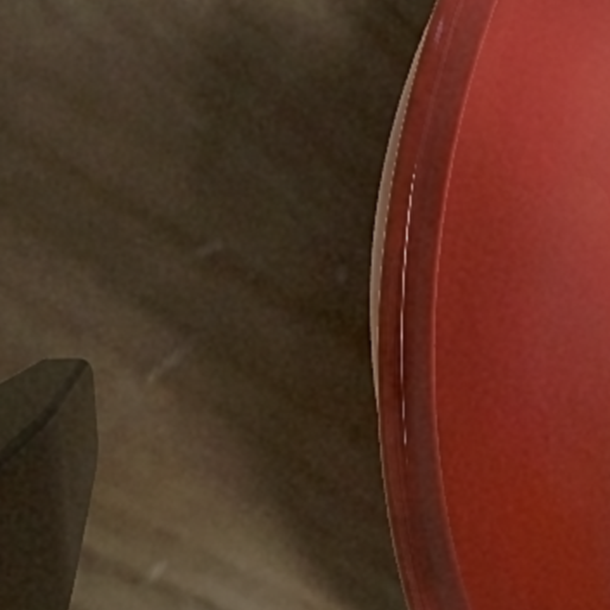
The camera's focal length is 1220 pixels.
> Determine whether the point at (600, 425) is positioned at a distance of less than 0.3 m from the camera. Return a boolean.
True
> For this image, determine the depth of the point at (467, 149). A rough figure will do. Use a full sentence.
The distance from the camera to the point at (467, 149) is 0.17 m.
> What's the range from the camera to the point at (479, 482)? A rough figure will do. Use a full sentence.
The distance from the camera to the point at (479, 482) comes out to 0.17 m.
> How far away does the point at (40, 44) sit from the point where this was shot? A rough figure will do. Use a full sentence.
From where the picture was taken, the point at (40, 44) is about 0.15 m away.
> How far back from the lens is the point at (419, 543)? A rough figure will do. Use a full sentence.
The distance from the camera to the point at (419, 543) is 0.12 m.
